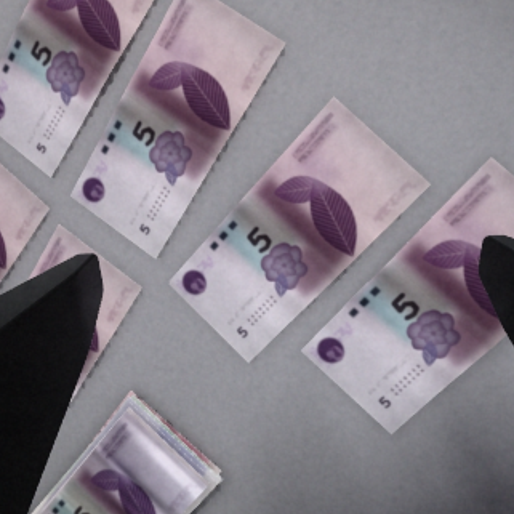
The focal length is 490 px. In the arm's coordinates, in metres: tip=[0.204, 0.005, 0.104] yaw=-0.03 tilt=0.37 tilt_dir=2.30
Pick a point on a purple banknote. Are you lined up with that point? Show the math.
Purple banknote: pixel (385, 329)
Going straight down, the gripper lands at: (341, 192)
Gap right in the image ≈ 0.021 m
Gap up in the image ≈ -0.069 m
Image right, in the arm's axes = (cos(yaw), sin(yaw)) = (cos(-0.03), sin(-0.03)) = (1.000, -0.030)
Image up, in the arm's axes = (-sin(yaw), cos(yaw)) = (0.030, 1.000)
Move = gap right × image right + gap up × image up = 0.021 × (1.000, -0.030) + (-0.069) × (0.030, 1.000) = (0.019, -0.070) m
Goal = tip + move = (0.204, 0.005) + (0.019, -0.070) = (0.223, -0.065) m
Length of the move = √(0.019² + (-0.070)²) = 0.073 m
Lined up (within 0.02 m)? 0.073 ≥ 0.02, so no
